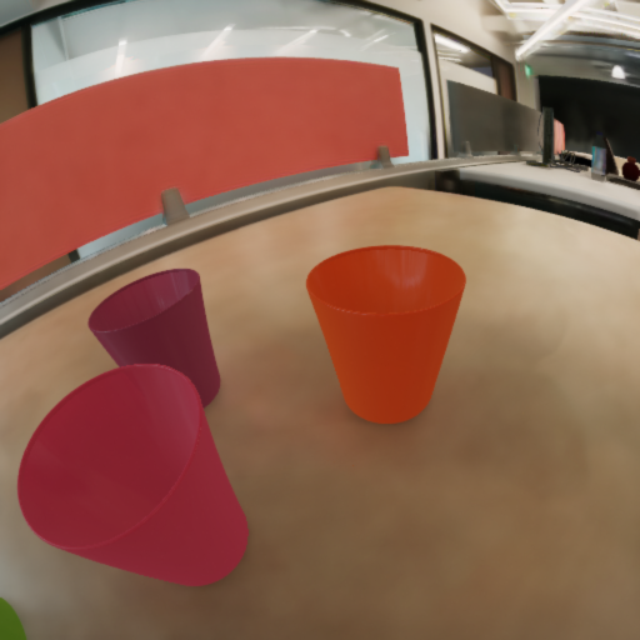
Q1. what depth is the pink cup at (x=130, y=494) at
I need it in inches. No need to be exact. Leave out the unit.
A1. 5

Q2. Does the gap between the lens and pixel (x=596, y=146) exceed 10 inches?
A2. Yep.

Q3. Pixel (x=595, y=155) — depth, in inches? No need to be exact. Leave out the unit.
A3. 31

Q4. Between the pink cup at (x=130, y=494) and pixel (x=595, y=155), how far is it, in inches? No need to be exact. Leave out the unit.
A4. 62

